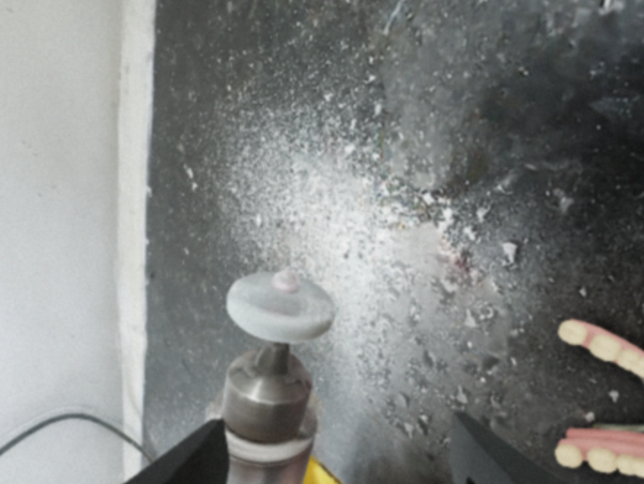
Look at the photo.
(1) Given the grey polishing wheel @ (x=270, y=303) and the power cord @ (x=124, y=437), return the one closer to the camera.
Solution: The grey polishing wheel.
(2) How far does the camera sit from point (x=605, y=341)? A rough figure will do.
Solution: 16 cm.
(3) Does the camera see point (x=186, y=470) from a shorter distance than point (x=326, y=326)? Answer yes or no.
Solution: Yes.
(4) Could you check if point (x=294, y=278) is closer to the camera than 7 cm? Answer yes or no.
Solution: No.
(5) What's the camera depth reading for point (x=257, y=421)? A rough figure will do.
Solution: 14 cm.
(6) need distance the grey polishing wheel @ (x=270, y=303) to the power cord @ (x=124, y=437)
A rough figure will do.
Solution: 48 cm.
